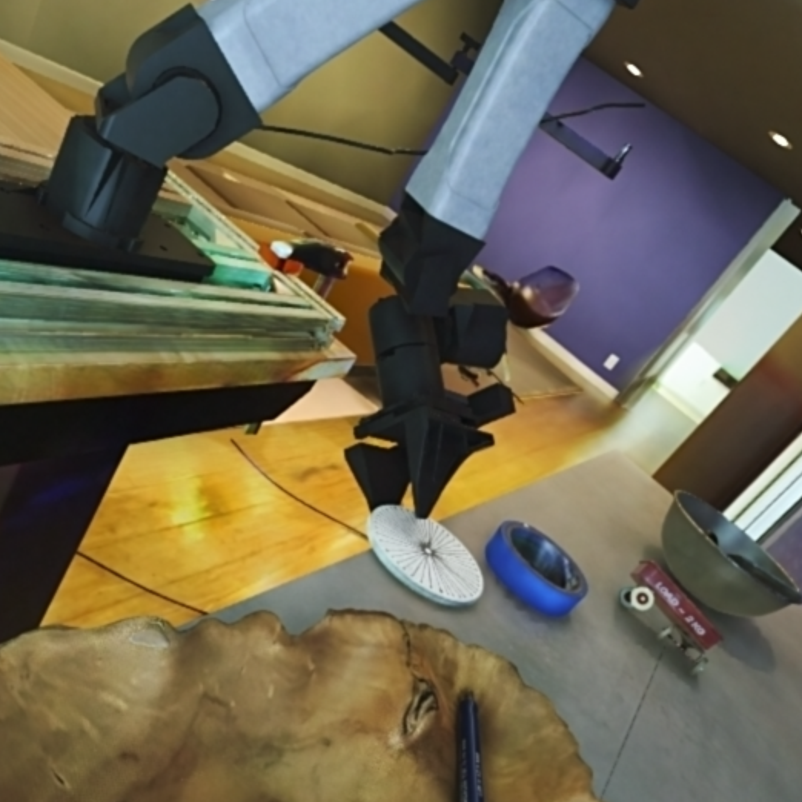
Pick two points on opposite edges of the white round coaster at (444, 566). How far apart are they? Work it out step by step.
Physical size: about 10.3 cm
Opposite edges: (377, 508), (472, 603)
Size in pixels = sqrt((472 - 377)^2 + (603 - 508)^2) = 134 px
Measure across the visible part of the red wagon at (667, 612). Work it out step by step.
Physical size: about 9.6 cm
Opposite edges: (630, 574), (703, 649)
Size in pixels = sqrt((703 - 630)^2 + (649 - 574)^2) = 105 px
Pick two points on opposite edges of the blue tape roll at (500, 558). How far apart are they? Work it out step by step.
Physical size: about 9.1 cm
Opposite edges: (494, 531), (575, 605)
Size in pixels = sqrt((575 - 494)^2 + (605 - 531)^2) = 110 px
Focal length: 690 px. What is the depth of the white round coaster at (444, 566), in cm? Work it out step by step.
Depth = focal length * physical size / size in pixels = 690 * 10.3 / 134 = 53.0 cm
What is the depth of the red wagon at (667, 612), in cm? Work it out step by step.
Depth = focal length * physical size / size in pixels = 690 * 9.6 / 105 = 63.1 cm
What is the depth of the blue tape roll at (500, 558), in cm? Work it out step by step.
Depth = focal length * physical size / size in pixels = 690 * 9.1 / 110 = 57.1 cm
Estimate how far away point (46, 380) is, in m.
0.414
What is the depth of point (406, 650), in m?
0.354
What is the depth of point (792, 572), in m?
1.566
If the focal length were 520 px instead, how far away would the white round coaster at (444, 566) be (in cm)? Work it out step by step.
Depth = focal length * physical size / size in pixels = 520 * 10.3 / 134 = 40.0 cm
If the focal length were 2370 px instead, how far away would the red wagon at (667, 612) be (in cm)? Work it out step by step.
Depth = focal length * physical size / size in pixels = 2370 * 9.6 / 105 = 216.7 cm
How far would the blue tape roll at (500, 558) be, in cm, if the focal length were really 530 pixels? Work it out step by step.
Depth = focal length * physical size / size in pixels = 530 * 9.1 / 110 = 43.8 cm
